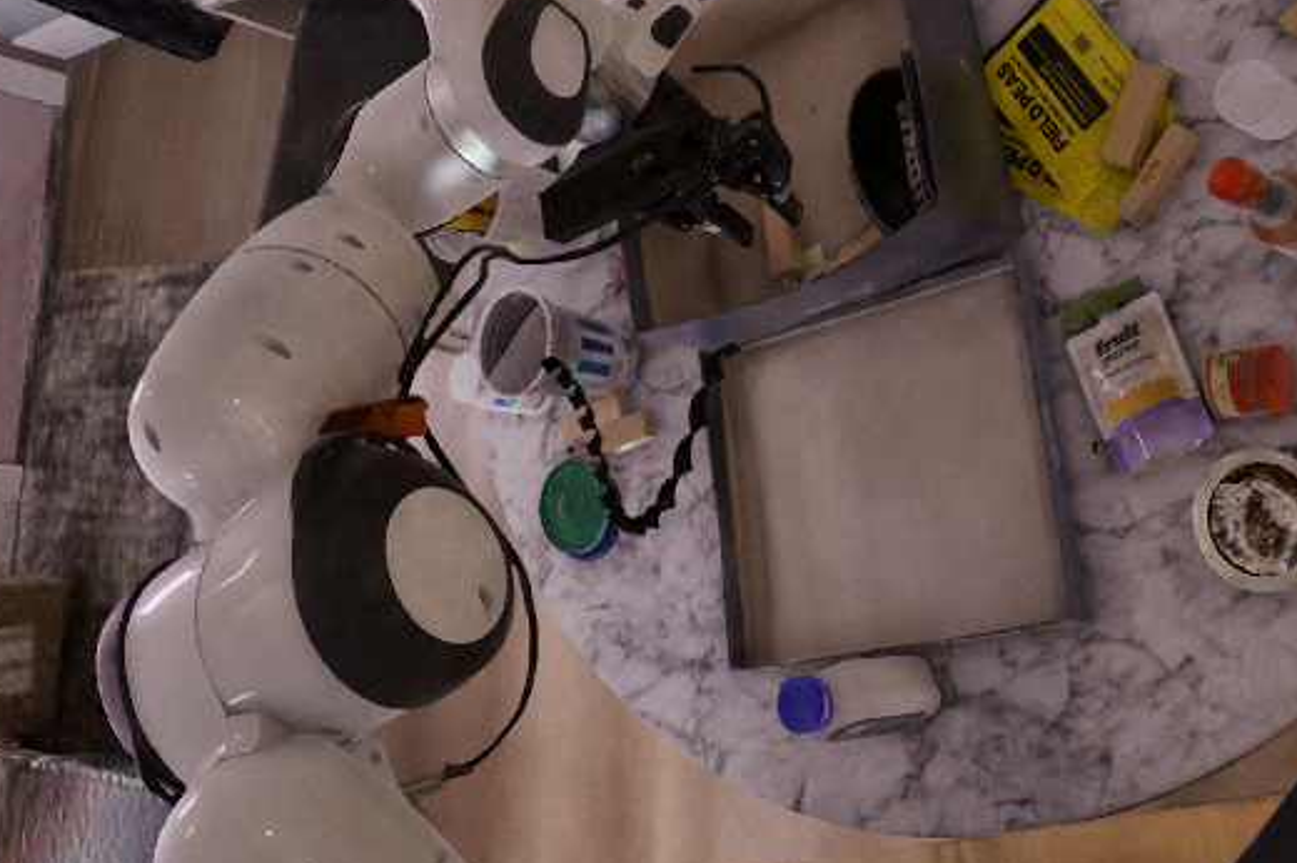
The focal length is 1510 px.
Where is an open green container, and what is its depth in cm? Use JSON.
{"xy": [1295, 500], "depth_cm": 94.1}
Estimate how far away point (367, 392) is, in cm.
71.8
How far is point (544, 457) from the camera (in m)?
1.453
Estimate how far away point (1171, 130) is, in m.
1.057
